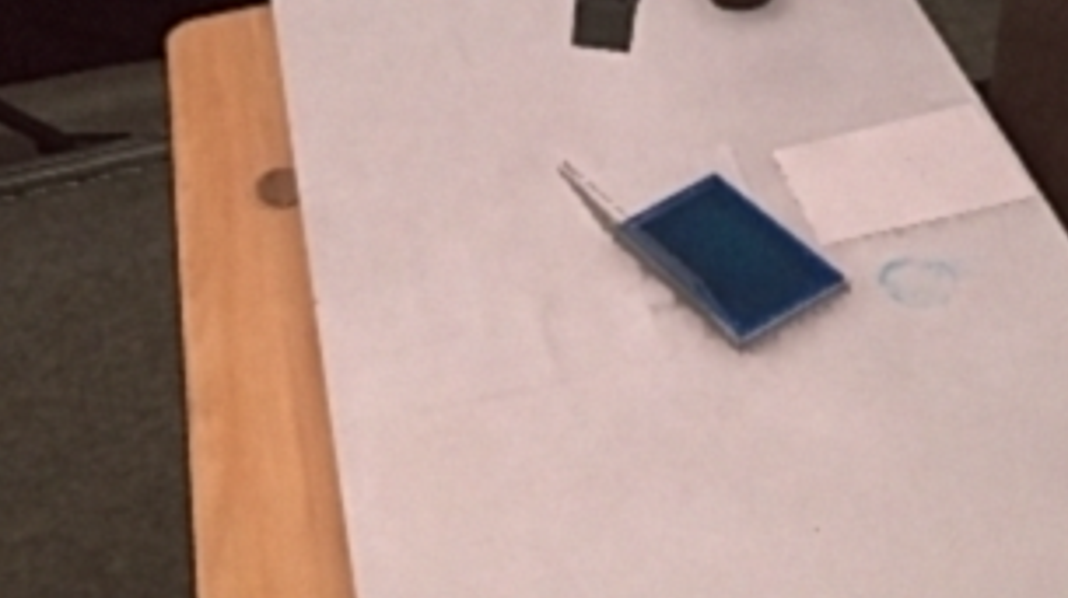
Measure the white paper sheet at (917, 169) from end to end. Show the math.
Physical span ≈ 14.7 cm
Edges: (795, 198), (1003, 150)
Span in pixels = sqrt((1003 - 795)^2 + (198 - 150)^2) = 213 px
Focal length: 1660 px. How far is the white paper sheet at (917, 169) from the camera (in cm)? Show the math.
Depth = focal length * physical span / span in pixels = 1660 * 14.7 / 213 = 114.6 cm
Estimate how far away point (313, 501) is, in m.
1.042
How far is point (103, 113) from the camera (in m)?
2.344
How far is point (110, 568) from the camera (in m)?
1.769
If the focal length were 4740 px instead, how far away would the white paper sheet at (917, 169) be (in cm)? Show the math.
Depth = focal length * physical span / span in pixels = 4740 * 14.7 / 213 = 327.1 cm
